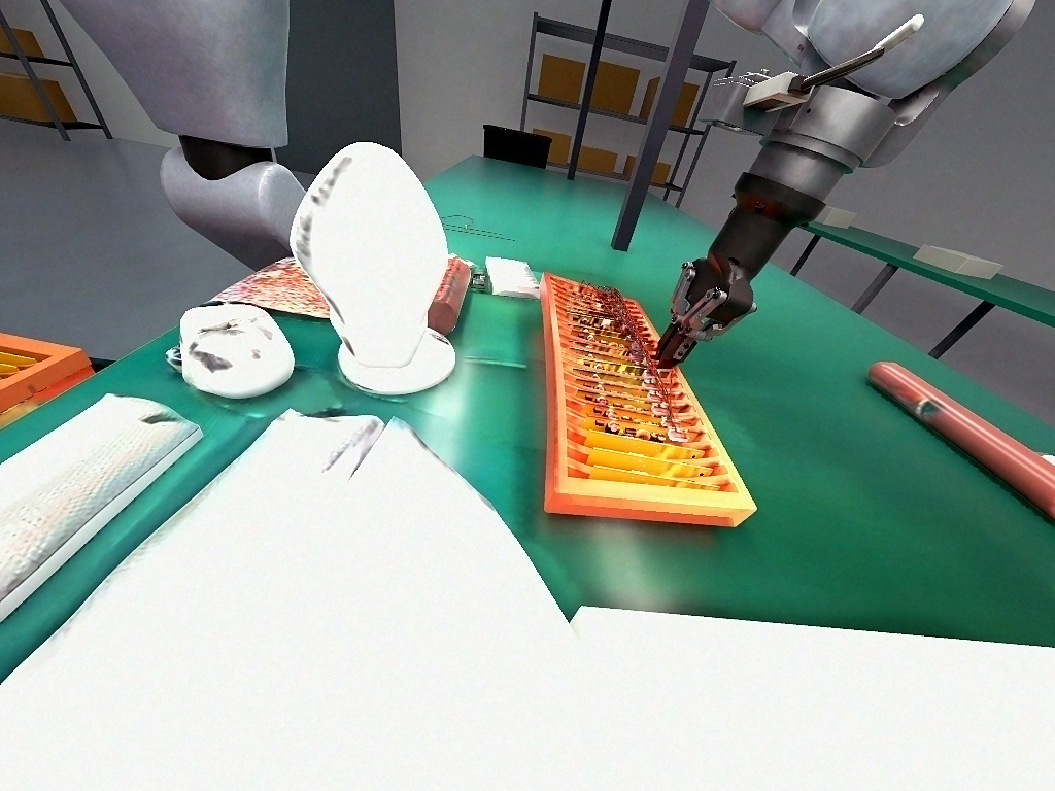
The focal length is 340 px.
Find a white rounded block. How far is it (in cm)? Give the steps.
Position in the image: (243, 367)
Edges: (237, 304), (237, 398)
Apparent size = 398 - 304 = 94 px
Actual size: about 8.5 cm
Distance = focal length * actual size / apparent size = 340 * 8.5 / 94 = 30.7 cm
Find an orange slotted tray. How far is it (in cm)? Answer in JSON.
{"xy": [588, 497], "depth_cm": 23.5}
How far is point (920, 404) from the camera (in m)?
0.462
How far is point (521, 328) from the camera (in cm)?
49.2
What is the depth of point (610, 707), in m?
0.138
